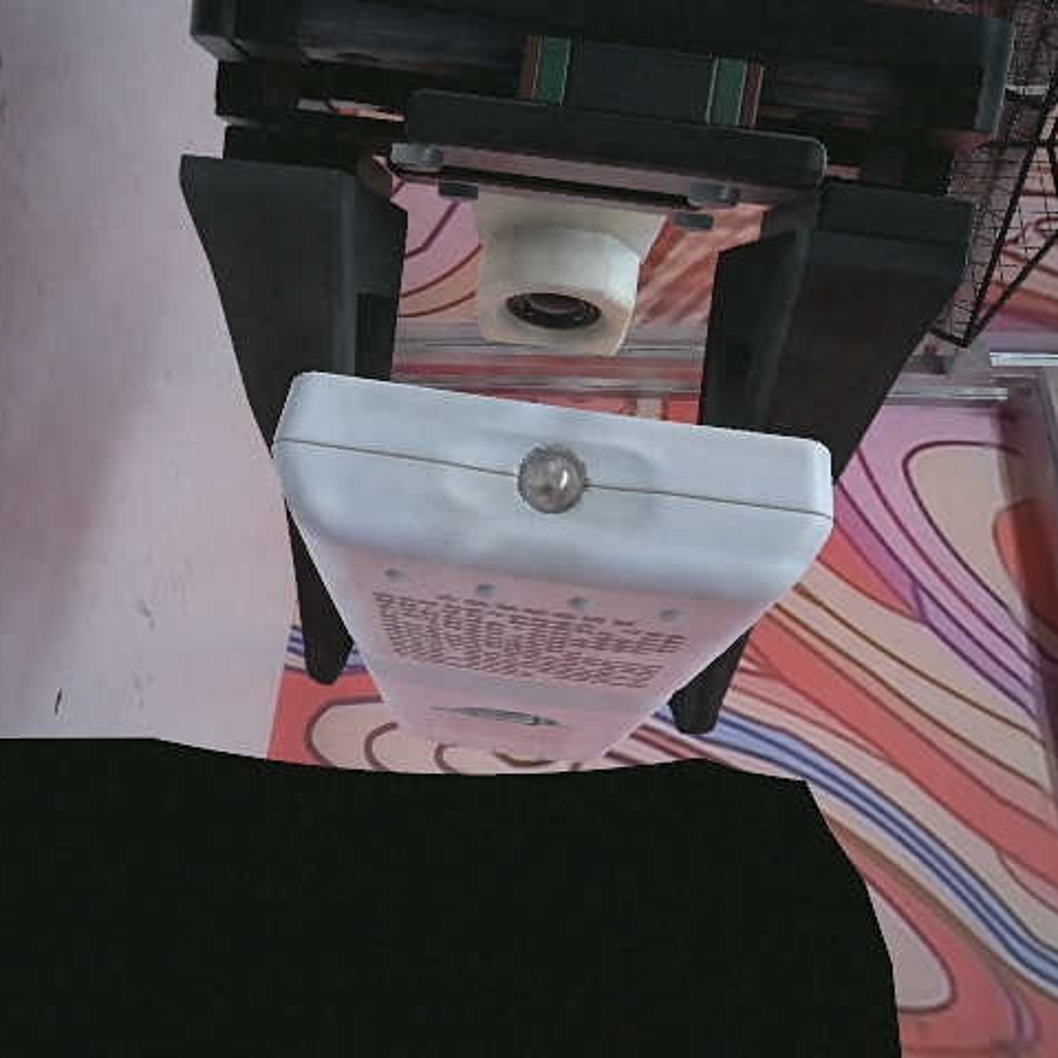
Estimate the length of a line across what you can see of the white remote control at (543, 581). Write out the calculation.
Actual span ≈ 4.2 cm
Endpoints: (308, 549), (766, 612)
Apparent span = √((766 - 308)² + (612 - 549)²) = 462 px
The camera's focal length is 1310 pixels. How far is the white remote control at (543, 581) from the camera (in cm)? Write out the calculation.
Distance = focal length × actual span / apparent span = 1310 × 4.2 / 462 = 11.9 cm
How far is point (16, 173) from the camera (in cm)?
34.2
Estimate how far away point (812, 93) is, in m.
0.164
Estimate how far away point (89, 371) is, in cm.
39.7
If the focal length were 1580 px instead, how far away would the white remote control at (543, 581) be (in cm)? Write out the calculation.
Distance = focal length × actual span / apparent span = 1580 × 4.2 / 462 = 14.4 cm
